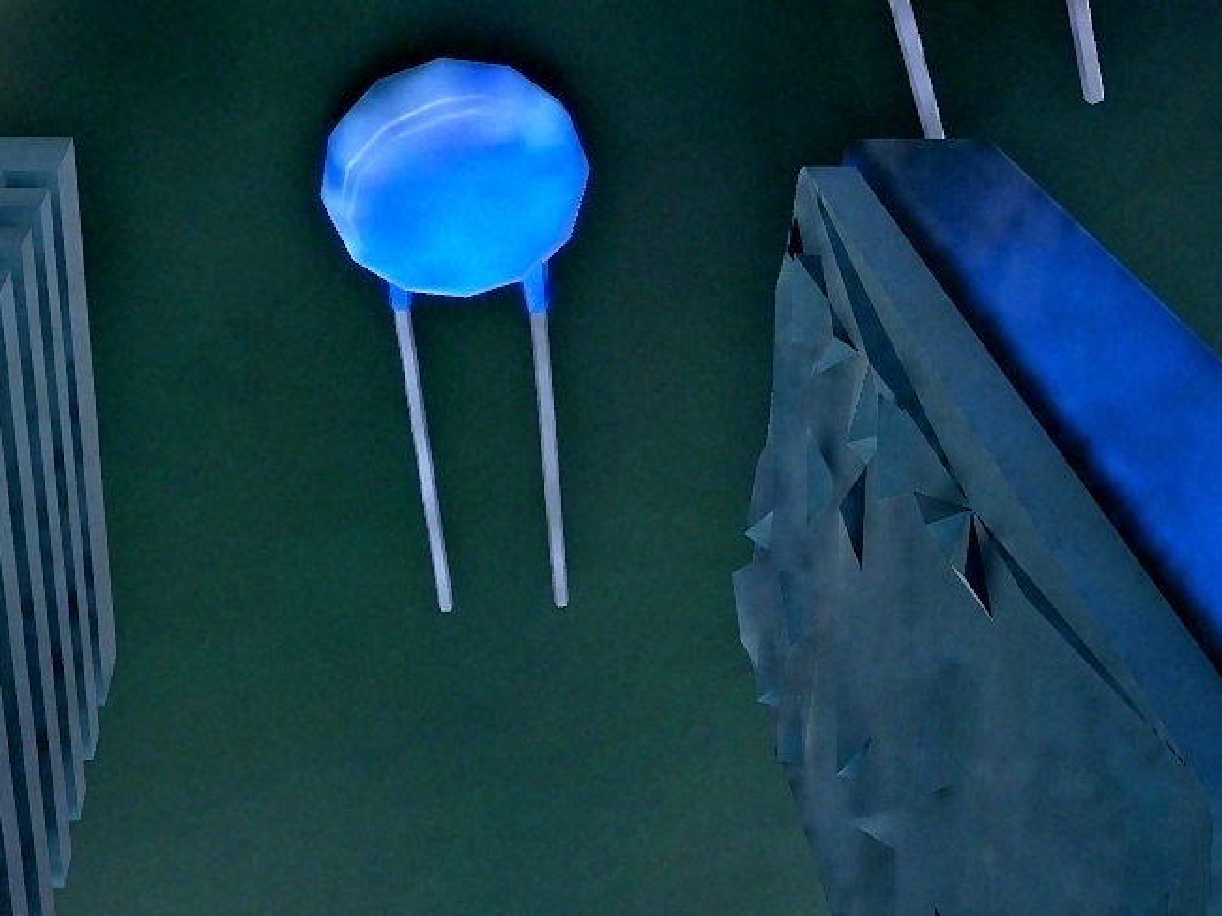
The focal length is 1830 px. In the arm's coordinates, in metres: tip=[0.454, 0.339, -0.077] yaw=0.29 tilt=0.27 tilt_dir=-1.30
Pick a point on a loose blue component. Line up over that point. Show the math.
Loose blue component: at (402, 203)
Going straight down, the gripper lands at: (414, 210)
Offset right in the picture ≈ -0.001 m
Offset up in the picture ≈ 0.001 m
Picture right, in the arm's axes = (cos(yaw), sin(yaw)) = (cos(0.29), sin(0.29)) = (0.958, 0.286)
Picture up, in the arm's axes = (-sin(yaw), cos(yaw)) = (-0.286, 0.958)
Move = offset right · picture right + offset up · picture up = -0.001 · (0.958, 0.286) + 0.001 · (-0.286, 0.958) = (-0.001, 0.001) m
New position = tip + move = (0.454, 0.339) + (-0.001, 0.001) = (0.453, 0.340) m
Length of the move = √((-0.001)² + 0.001²) = 0.001 m
Lined up to begin with (within 0.02 m)? 0.001 < 0.02, so yes
